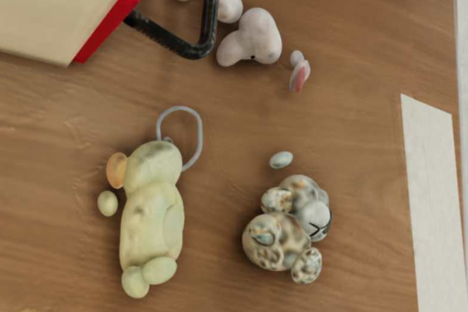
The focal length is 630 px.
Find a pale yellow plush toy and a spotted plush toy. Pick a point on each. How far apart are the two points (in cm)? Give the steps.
Pale yellow plush toy: pixel (146, 192), depth: about 32.2 cm
Spotted plush toy: pixel (305, 214), depth: about 35.3 cm
Difference across the image: about 8.9 cm
Depth difference = 35.3 - 32.2 = 3.1 cm
Distance = sqrt(difference across the image^2 + depth difference^2) = sqrt(8.9^2 + 3.1^2) = 9.4 cm
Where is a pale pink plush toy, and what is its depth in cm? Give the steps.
Position in the image: (254, 35)
Edges: (224, 38), (280, 34)
Span in the image = sqrt((280 - 224)^2 + (38 - 34)^2) = 56 px
Actual span: about 3.5 cm
Depth = focal length * actual span / span in the image = 630 * 3.5 / 56 = 39.4 cm
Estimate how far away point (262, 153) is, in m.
0.391
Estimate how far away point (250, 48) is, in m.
0.384
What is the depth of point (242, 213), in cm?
37.3
